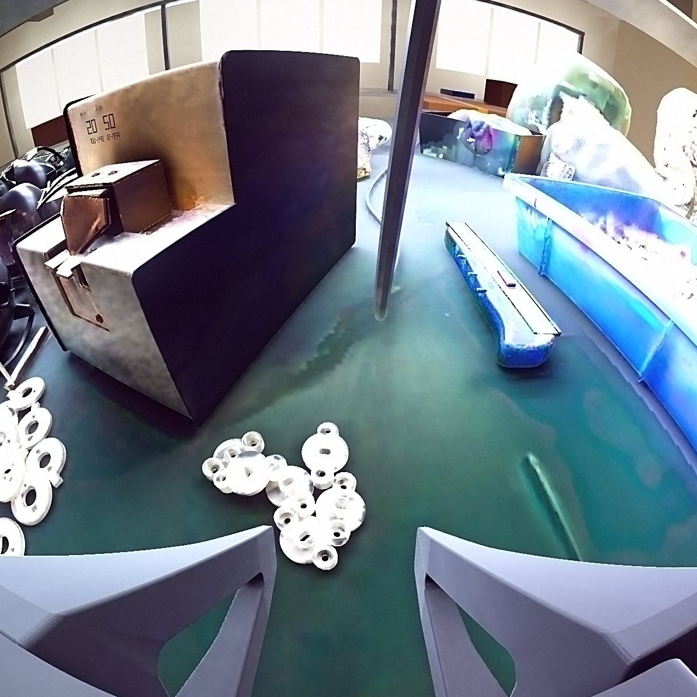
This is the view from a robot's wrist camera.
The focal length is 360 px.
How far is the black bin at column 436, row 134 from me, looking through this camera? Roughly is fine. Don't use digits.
Fifty centimetres
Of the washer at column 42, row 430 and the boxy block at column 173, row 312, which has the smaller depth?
The boxy block
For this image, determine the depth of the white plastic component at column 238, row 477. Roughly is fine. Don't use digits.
Thirteen centimetres
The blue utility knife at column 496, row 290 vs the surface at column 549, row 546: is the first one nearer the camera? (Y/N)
N
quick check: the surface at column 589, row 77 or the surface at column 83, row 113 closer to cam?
The surface at column 83, row 113
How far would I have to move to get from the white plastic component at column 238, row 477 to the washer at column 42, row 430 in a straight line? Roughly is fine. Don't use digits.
Twelve centimetres
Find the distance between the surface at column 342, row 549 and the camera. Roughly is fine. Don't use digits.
Eleven centimetres
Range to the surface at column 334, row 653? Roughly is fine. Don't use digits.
Nine centimetres
